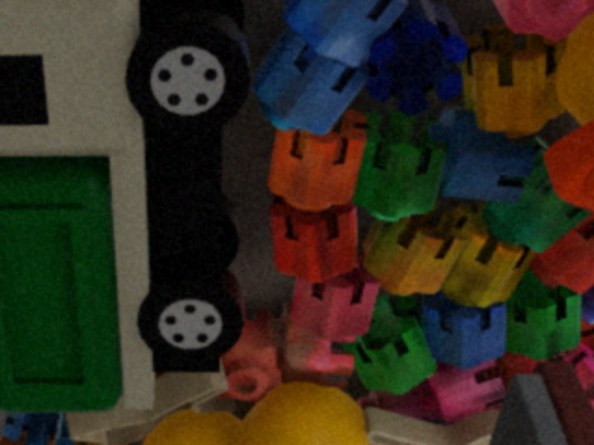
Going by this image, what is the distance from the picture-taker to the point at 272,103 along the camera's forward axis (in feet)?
0.681

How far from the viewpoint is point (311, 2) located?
19.8 cm

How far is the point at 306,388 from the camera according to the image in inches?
9.64

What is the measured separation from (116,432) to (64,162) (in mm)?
95

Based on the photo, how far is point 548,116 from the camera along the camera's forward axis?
214mm

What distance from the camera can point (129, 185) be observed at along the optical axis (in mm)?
190

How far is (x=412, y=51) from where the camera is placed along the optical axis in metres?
0.216

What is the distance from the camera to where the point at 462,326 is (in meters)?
0.238

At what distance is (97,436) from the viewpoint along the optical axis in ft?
0.820

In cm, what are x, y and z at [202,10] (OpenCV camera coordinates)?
(-1.6, -3.5, 17.8)

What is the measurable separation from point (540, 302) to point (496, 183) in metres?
0.034

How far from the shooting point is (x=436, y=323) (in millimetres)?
242

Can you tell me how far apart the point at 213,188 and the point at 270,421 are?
0.066m

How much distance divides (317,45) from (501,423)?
0.092 metres

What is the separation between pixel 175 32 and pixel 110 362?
0.237 feet

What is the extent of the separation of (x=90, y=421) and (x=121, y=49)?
3.93 inches

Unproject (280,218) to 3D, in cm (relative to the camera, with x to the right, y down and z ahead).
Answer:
(-0.4, -0.1, 22.4)

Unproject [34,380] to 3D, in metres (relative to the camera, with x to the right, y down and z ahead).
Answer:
(-0.053, 0.032, 0.211)
